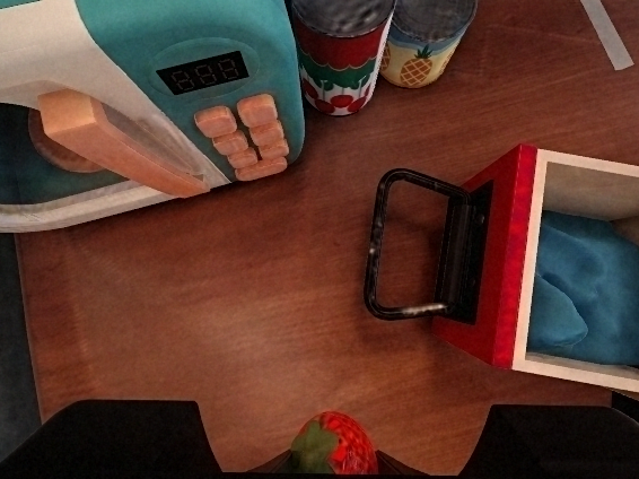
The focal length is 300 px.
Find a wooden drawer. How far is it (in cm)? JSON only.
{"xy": [479, 294], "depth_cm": 16.3}
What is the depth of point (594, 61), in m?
0.25
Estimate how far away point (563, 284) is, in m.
0.18
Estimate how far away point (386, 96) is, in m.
0.24
